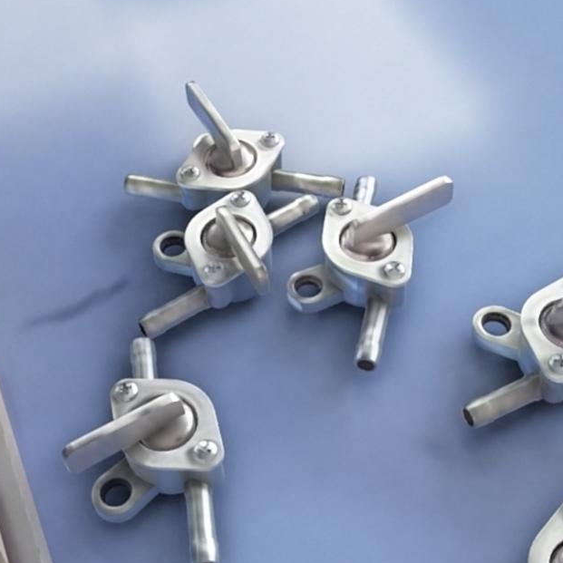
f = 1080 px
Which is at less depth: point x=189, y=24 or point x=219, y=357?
Point x=219, y=357
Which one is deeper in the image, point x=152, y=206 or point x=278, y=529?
Point x=152, y=206
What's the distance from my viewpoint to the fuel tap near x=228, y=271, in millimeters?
250 millimeters
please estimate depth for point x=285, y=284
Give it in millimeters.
267 millimeters
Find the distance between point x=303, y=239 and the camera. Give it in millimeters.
275 millimeters
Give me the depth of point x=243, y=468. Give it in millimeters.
237 millimeters
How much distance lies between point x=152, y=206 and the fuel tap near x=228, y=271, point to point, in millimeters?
44 millimeters
